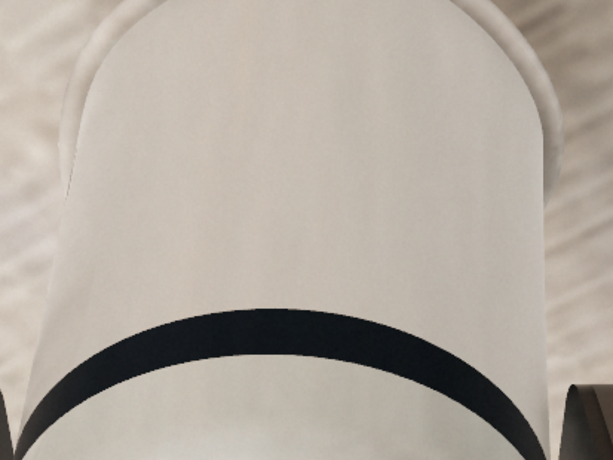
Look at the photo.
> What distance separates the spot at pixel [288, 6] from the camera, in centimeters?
About 14 cm
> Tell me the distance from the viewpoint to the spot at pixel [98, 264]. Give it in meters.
About 0.11 m
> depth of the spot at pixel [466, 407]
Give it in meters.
About 0.10 m
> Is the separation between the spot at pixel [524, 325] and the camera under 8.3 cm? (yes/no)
No
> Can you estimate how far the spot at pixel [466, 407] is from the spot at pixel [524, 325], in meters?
About 0.02 m
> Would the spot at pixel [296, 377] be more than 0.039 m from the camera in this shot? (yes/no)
Yes
